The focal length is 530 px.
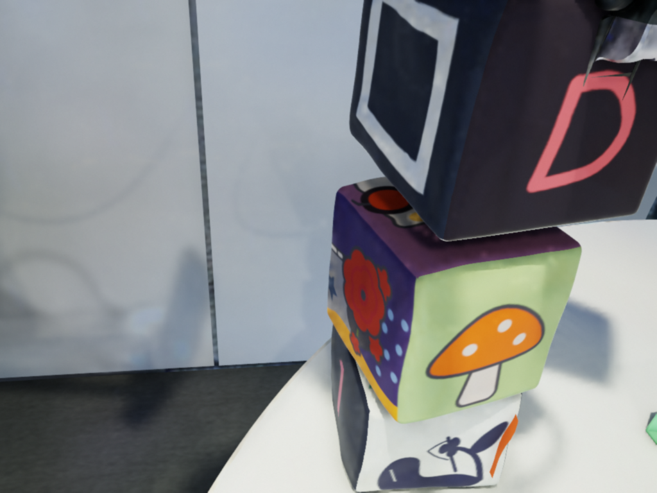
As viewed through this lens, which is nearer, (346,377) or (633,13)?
(633,13)

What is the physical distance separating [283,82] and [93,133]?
33.9 centimetres

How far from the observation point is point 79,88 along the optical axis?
87.3cm

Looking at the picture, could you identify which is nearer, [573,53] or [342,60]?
[573,53]

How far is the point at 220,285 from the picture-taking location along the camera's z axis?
115.0 centimetres

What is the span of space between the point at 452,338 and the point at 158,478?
1.03 meters

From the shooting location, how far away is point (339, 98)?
3.103ft

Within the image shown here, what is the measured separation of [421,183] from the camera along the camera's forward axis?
17.8 cm

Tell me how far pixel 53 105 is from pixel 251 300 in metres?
0.55

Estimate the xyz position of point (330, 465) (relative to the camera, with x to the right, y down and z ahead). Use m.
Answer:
(0.001, 0.122, 0.298)

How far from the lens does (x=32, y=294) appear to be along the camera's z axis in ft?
3.59

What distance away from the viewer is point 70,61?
847 mm

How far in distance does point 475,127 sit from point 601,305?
0.34 meters

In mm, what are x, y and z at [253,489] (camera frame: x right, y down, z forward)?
(-40, 129, 283)

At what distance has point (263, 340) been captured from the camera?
1264 mm

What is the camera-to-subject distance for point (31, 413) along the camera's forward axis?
1.16 m

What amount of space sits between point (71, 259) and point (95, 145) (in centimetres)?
25.9

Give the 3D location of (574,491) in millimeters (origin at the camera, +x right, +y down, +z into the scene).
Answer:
(137, 136, 296)

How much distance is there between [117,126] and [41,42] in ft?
0.54

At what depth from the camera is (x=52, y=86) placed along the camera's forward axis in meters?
0.86

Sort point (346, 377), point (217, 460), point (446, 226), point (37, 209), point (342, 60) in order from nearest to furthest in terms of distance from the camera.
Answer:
1. point (446, 226)
2. point (346, 377)
3. point (342, 60)
4. point (37, 209)
5. point (217, 460)

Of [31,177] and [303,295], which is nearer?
[31,177]

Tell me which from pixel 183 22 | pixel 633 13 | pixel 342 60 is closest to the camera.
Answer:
pixel 633 13
